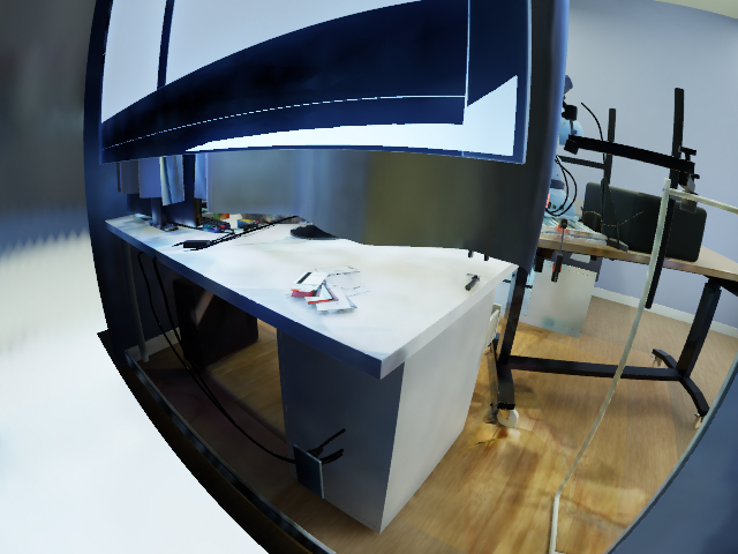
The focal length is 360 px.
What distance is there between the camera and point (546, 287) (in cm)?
210.5

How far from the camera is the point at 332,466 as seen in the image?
873mm

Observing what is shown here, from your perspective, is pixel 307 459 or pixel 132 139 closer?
pixel 307 459

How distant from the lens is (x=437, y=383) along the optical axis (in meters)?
0.833

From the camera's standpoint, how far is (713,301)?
1139 mm

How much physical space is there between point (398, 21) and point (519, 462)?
1351 mm

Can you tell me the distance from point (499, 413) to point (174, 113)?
58.21 inches

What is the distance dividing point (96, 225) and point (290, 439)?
48.86 inches

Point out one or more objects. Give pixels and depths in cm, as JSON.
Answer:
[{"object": "white cards", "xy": [341, 305], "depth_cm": 58.9}]

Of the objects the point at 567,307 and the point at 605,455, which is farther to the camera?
the point at 567,307

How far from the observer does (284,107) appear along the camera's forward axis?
44.3cm

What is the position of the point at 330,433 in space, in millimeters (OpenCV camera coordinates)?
(-97, 391, 833)

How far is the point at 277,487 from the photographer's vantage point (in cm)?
99.0

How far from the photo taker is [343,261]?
0.847 meters

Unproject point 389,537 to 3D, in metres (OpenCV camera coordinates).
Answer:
(0.058, 0.750, 0.842)

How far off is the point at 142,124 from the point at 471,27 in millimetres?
882

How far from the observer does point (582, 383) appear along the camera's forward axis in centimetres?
156.7

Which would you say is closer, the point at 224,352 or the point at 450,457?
the point at 450,457
